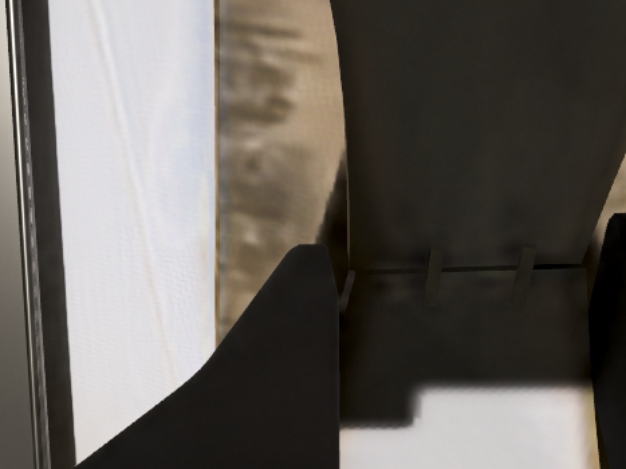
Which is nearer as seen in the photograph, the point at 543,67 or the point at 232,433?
the point at 232,433

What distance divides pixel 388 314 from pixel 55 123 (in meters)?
0.10

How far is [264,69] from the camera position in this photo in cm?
14.1

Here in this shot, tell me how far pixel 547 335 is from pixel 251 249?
8.0 centimetres

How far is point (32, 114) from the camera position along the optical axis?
0.549ft

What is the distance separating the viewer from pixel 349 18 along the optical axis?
7.0cm

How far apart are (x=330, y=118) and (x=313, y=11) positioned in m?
0.02

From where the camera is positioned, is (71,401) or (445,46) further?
(71,401)

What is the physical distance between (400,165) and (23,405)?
13.1cm

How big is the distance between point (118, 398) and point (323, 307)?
14.9 cm

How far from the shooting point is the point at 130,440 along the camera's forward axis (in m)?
0.04

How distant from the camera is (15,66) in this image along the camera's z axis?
14.6 centimetres

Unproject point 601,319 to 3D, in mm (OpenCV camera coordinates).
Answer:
(25, 7, 85)

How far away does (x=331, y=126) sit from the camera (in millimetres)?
143

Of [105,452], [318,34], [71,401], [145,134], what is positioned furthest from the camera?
[71,401]

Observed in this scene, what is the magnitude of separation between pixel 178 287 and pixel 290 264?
0.11 metres

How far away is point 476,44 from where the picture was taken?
7.1 centimetres

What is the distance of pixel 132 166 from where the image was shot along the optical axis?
0.17m

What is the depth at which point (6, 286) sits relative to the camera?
0.557 feet

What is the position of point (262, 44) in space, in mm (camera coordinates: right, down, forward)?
(-7, -27, 139)

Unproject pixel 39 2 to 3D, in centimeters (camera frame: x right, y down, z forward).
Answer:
(-4.4, -3.8, 15.5)

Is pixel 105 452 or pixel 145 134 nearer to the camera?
pixel 105 452

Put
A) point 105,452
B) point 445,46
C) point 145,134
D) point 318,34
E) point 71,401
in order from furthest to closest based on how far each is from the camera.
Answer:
point 71,401 > point 145,134 > point 318,34 > point 445,46 > point 105,452
